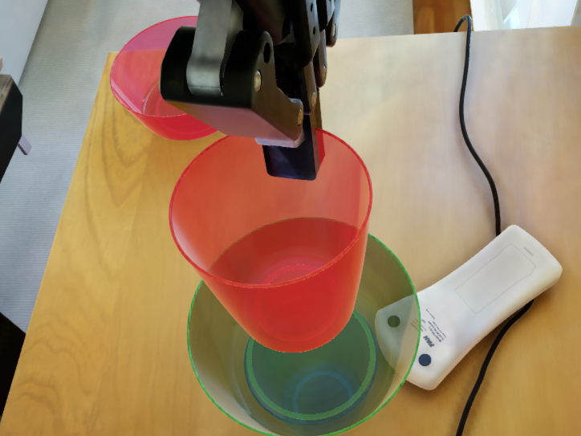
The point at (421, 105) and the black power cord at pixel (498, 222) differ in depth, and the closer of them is the black power cord at pixel (498, 222).
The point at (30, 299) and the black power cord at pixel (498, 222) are 1175 mm apart.
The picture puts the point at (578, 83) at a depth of 553 mm.
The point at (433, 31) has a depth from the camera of 1662 mm.
